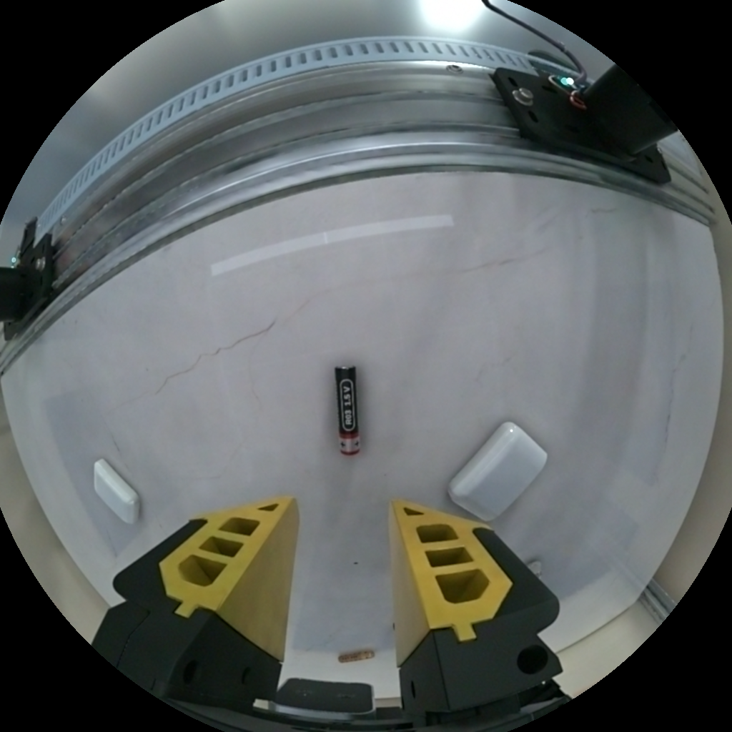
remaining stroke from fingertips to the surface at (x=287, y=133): 73 mm
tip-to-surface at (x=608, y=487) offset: Right: 207 mm, down: 61 mm and forward: 29 mm
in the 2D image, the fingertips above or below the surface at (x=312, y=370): Below
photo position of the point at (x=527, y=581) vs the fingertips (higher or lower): Lower
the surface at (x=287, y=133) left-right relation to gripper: Left
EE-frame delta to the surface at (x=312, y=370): Left: 18 mm, up: 36 mm and forward: 50 mm
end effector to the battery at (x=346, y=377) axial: 40 mm
